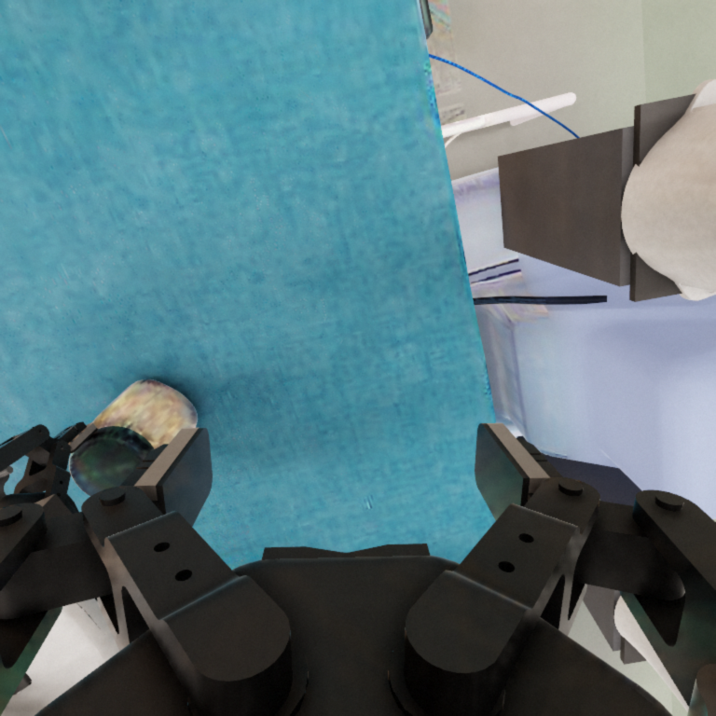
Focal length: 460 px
How far does the camera sit from the jar at [164, 415] in centimetres?
41.7 cm
How far does the camera sit from the surface at [599, 165] in centimetres?
43.8 cm
How far does the camera sit from the surface at [703, 219] in centimetres?
34.0 cm
How far does the camera sit from the surface at [485, 475] in centimetres?
13.9 cm
